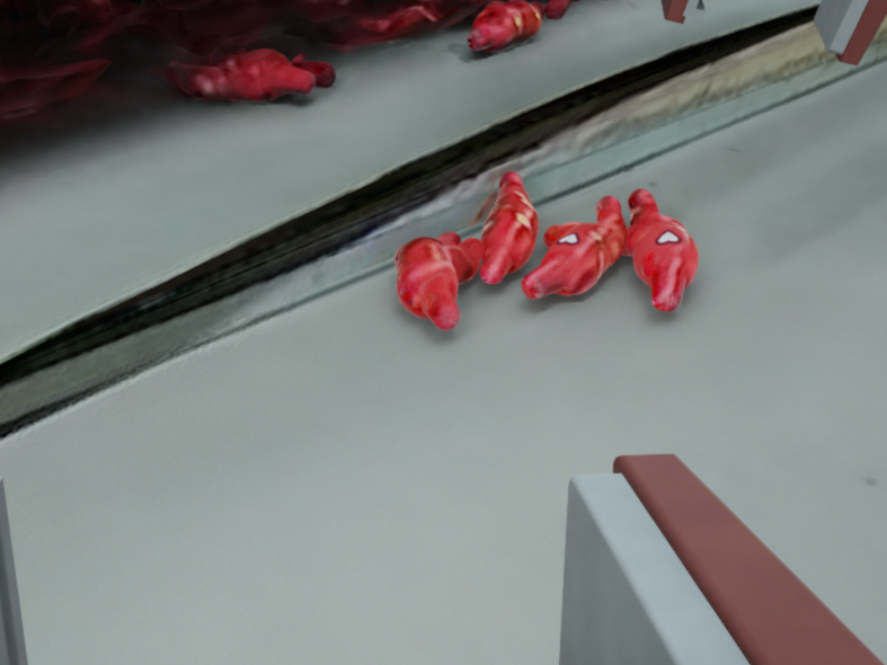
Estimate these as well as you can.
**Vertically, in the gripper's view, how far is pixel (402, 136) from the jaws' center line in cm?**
A correction of 0.2cm up.

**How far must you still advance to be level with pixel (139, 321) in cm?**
Around 19.3cm to go.

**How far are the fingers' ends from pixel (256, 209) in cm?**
approx 21.1cm

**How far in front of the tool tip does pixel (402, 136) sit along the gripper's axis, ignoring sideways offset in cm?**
Something like 24.7cm.

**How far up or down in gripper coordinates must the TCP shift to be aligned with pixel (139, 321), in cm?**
Go 3.1cm down.

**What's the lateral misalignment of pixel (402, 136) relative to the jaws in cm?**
Looks like 2.7cm right.

